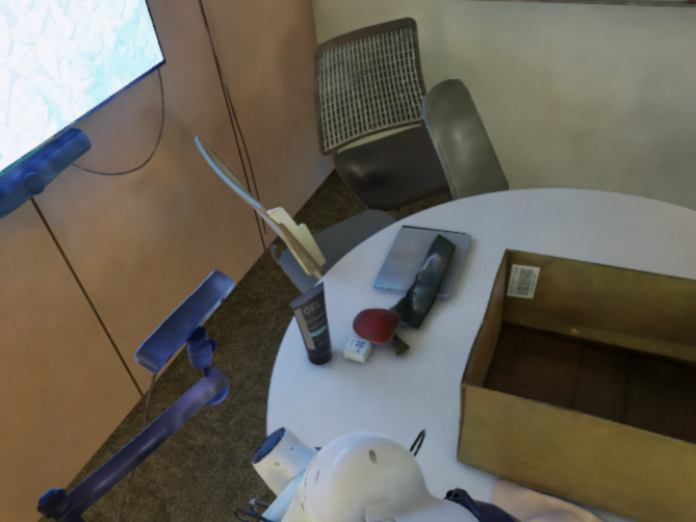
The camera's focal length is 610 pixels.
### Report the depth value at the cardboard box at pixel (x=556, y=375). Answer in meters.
The cardboard box at pixel (x=556, y=375) sits about 1.28 meters away.

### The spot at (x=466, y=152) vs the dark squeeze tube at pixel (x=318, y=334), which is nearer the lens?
the dark squeeze tube at pixel (x=318, y=334)

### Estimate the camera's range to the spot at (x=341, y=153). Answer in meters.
Roughly 2.54 meters from the viewpoint.

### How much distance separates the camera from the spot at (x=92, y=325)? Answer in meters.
About 1.96 meters from the camera.

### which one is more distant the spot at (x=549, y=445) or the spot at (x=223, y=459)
The spot at (x=223, y=459) is the more distant one.

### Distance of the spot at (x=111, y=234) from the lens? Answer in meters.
Estimated at 1.95 meters.

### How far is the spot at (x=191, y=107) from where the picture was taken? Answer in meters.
It's about 2.16 meters away.

